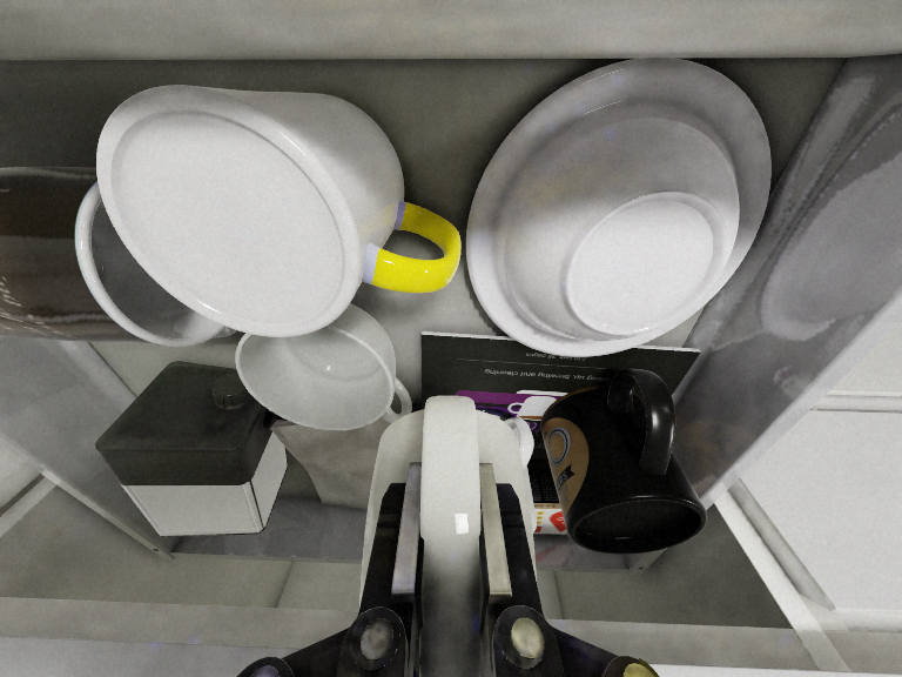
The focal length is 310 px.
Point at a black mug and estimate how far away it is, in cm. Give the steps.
Pixel: (614, 489)
Opposite edges: (555, 485), (671, 451)
Span in pixels = √((671 - 555)² + (485 - 451)²) = 121 px
Physical span ≈ 8.1 cm
Distance from the camera = focal length · physical span / span in pixels = 310 · 8.1 / 121 = 20.8 cm
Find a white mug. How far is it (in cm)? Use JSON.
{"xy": [244, 171], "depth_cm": 9.1}
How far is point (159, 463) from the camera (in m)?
0.213
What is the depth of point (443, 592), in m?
0.073
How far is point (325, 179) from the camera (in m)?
0.090
